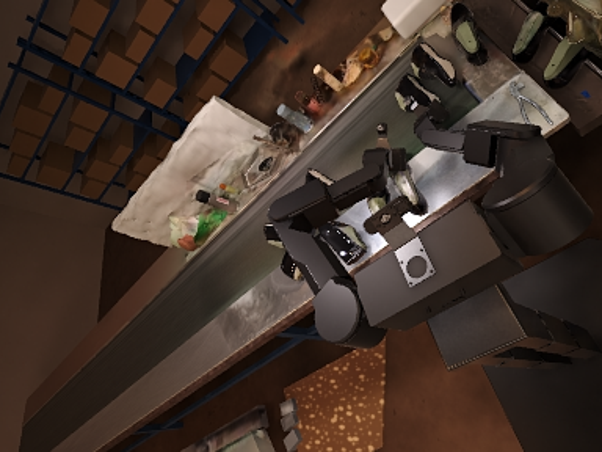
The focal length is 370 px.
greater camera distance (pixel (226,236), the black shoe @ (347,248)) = Pixel (226,236).
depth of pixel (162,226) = 2.3 m.
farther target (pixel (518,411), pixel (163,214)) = Pixel (163,214).
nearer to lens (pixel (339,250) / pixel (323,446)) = Pixel (339,250).
